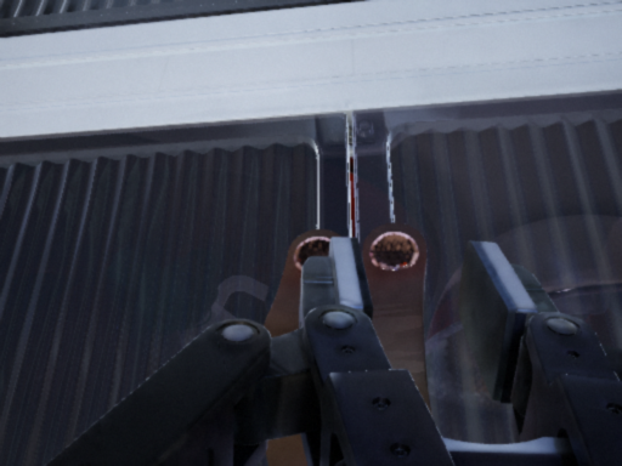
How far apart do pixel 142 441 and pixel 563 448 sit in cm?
5.9

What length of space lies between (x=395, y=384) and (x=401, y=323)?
3.62 inches

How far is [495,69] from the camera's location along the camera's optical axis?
0.829 ft

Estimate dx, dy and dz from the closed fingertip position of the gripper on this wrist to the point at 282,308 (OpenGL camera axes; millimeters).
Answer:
(-32, -11, -32)

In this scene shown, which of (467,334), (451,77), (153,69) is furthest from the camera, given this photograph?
(153,69)

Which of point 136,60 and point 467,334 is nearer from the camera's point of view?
point 467,334

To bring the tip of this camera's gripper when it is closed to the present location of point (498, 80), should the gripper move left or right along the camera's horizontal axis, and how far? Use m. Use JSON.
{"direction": "right", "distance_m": 0.047}

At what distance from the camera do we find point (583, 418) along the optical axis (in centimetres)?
9.1

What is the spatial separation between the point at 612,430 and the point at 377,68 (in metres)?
0.195

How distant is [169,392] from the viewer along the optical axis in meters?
0.100

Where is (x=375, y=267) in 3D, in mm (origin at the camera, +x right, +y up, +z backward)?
(21, -11, -211)

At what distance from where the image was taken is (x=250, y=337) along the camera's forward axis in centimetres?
11.4

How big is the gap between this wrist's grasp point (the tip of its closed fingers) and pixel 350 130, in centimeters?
10.2

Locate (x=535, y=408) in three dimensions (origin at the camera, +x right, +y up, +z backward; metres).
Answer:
(0.038, -0.030, -0.113)

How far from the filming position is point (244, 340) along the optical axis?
0.113m

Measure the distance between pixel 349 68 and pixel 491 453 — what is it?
0.642ft

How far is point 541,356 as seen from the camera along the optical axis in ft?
0.374

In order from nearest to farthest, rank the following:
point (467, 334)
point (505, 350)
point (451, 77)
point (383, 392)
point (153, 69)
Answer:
point (383, 392) < point (505, 350) < point (467, 334) < point (451, 77) < point (153, 69)

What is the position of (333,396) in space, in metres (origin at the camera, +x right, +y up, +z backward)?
(0.003, -0.023, -0.094)

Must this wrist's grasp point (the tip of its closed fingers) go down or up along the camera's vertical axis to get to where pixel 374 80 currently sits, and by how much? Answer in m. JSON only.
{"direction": "up", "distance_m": 0.071}

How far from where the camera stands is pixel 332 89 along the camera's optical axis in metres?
0.258

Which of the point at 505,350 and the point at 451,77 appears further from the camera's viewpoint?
the point at 451,77

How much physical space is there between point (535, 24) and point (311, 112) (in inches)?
3.79

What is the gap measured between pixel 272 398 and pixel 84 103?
0.638ft

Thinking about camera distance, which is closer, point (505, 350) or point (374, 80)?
point (505, 350)

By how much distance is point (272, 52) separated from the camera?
273mm

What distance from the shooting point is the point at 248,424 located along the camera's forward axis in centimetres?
11.5
